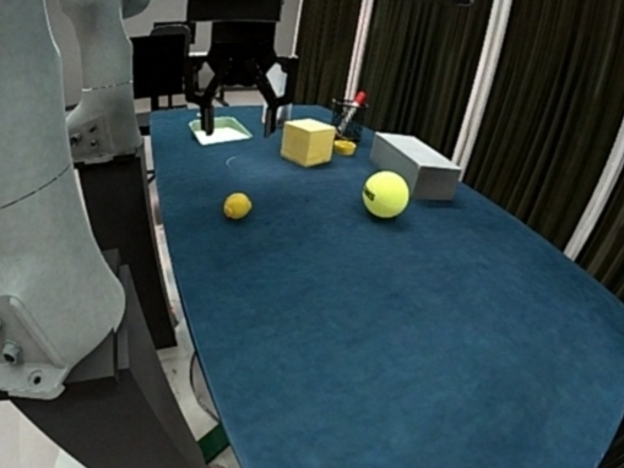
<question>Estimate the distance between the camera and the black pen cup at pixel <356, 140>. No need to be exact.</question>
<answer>79 cm</answer>
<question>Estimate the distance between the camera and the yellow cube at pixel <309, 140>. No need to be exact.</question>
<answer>58 cm</answer>
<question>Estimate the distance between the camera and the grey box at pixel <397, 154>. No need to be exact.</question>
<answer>58 cm</answer>
